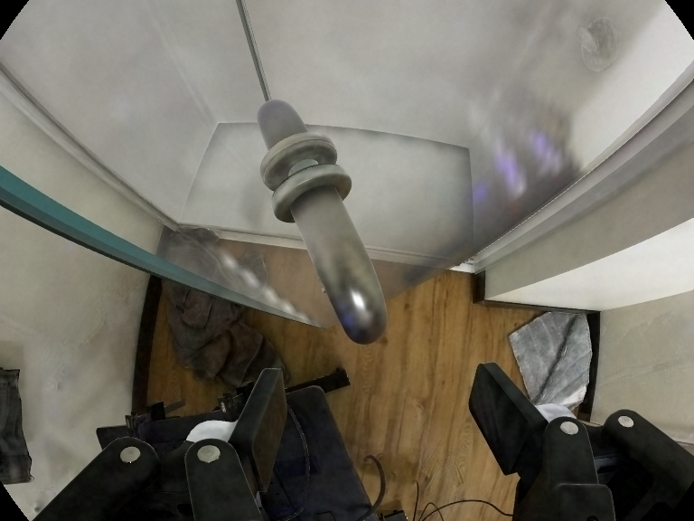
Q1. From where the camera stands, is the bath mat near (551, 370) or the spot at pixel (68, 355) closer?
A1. spot at pixel (68, 355)

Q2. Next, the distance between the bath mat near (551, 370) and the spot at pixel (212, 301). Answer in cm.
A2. 168.3

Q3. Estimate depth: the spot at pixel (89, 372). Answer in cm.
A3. 72.2

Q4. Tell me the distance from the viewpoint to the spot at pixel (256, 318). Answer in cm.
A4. 120.3

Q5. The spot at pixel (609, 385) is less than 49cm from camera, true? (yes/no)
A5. no

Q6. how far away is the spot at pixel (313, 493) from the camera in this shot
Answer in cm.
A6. 39.1

